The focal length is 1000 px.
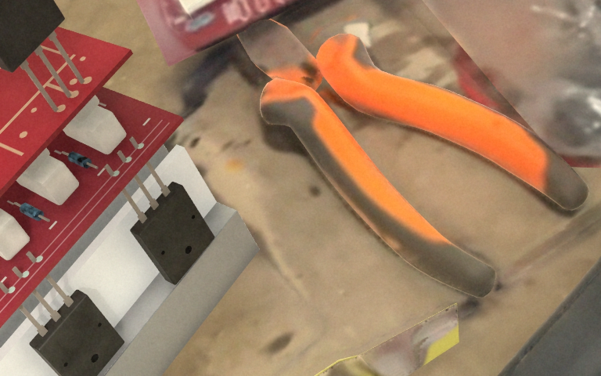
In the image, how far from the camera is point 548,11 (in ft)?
1.046

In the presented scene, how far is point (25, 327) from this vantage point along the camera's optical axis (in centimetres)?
28.9

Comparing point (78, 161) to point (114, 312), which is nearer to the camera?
point (78, 161)

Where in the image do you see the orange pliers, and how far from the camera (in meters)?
(287, 89), 0.366 meters

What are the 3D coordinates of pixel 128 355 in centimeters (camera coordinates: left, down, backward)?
(5.3, 5.2, -31.0)

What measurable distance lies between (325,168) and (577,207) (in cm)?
8.4

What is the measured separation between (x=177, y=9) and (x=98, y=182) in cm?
15.6

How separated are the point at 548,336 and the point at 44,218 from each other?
0.462 ft

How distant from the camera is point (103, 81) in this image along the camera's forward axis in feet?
0.900

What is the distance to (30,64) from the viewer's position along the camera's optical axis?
28.9cm

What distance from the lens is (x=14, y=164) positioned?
0.862ft

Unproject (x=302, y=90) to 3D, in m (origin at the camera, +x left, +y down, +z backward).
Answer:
(-0.001, -0.035, -0.364)

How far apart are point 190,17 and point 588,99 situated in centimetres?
17.7

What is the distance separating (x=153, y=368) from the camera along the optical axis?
322mm

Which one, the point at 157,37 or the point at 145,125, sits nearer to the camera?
the point at 145,125

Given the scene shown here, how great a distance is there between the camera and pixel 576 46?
1.028 ft

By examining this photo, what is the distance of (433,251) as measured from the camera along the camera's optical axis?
306 millimetres

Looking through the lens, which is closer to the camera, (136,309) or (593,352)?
(593,352)
